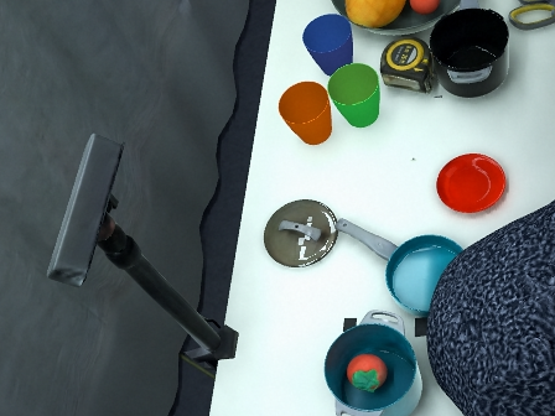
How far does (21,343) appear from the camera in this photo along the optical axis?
4.888 feet

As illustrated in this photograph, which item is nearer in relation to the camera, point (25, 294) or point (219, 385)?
point (219, 385)

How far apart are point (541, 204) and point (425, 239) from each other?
16.6cm

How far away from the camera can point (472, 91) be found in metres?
1.269

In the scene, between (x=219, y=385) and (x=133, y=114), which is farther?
(x=133, y=114)

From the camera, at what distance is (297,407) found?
1126mm

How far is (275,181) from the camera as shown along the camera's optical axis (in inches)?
51.83

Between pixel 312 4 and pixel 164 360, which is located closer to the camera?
pixel 312 4

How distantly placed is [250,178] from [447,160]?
0.303 m

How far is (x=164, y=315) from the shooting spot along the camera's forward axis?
6.466 feet

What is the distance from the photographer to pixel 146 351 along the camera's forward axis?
1.883 meters

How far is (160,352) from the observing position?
1.956m

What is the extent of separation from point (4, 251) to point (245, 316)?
0.465 m

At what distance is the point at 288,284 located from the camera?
4.009 feet

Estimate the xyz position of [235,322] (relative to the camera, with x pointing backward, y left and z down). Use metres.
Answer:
(-1.214, 0.059, 0.164)

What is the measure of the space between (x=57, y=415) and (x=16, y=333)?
0.204 metres

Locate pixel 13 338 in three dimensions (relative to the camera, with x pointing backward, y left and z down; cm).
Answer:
(-146.8, 45.9, 22.7)
